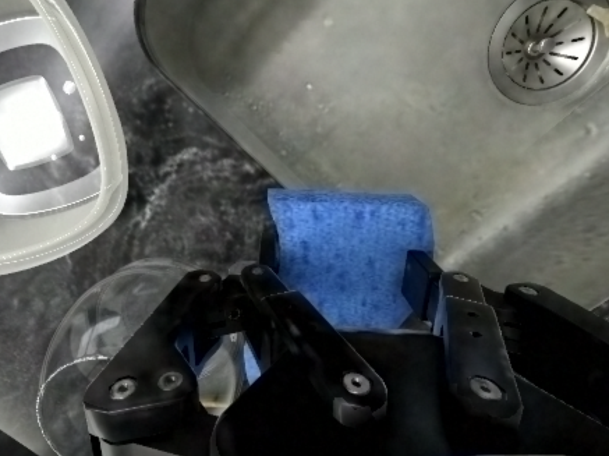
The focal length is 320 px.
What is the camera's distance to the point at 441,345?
98 mm

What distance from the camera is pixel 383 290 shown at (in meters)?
0.161

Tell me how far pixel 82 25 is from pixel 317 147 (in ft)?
0.794

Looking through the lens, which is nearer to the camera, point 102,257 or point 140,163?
point 140,163

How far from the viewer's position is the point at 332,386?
70 mm

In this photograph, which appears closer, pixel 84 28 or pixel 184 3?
pixel 84 28

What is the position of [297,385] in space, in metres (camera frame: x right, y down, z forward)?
(-0.004, 0.035, 0.078)

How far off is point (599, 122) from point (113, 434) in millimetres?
481

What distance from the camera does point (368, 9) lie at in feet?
1.049

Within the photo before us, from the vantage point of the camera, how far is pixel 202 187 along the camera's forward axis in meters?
0.220

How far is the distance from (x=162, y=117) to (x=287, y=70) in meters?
0.176

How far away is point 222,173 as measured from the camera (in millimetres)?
218

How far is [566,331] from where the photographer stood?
110 mm

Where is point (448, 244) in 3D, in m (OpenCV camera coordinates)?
(0.153, 0.014, 0.413)

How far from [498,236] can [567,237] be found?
58 millimetres

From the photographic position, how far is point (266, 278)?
0.373 feet

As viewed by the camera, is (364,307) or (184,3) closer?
(364,307)

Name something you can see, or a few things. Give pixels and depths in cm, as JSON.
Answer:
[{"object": "sink strainer", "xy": [544, 43], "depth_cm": 35.9}]
